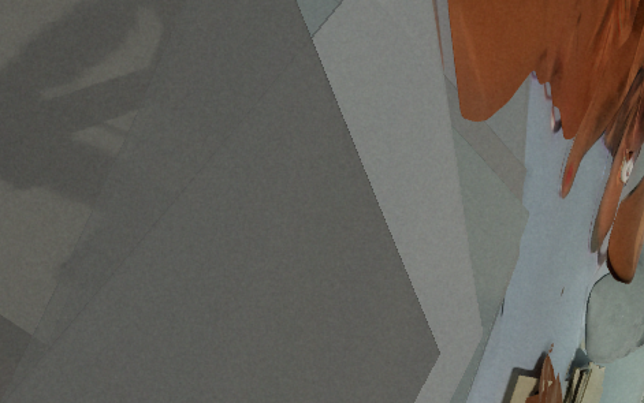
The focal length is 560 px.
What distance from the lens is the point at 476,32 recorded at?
0.231 meters

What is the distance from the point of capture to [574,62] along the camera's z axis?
353 millimetres

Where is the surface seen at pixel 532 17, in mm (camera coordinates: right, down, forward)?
(108, -93, 283)

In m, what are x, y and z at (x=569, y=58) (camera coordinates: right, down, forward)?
(0.156, -0.089, 0.345)

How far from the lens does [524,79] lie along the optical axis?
29.6 centimetres

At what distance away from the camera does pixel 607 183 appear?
0.536m

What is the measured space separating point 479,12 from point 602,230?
0.452 meters

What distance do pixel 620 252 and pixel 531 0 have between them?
45.9cm

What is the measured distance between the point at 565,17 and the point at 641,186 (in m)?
0.424

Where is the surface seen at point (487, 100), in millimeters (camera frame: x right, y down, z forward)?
(78, -47, 258)

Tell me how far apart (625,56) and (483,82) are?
0.272m

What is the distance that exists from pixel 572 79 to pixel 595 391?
54.1 centimetres

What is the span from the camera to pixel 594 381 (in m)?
0.679

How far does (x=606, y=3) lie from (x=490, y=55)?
0.183 m

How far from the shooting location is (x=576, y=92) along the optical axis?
364mm

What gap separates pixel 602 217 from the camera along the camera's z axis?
1.869 ft

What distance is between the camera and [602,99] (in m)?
0.439

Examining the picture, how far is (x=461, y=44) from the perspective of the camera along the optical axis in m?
0.223
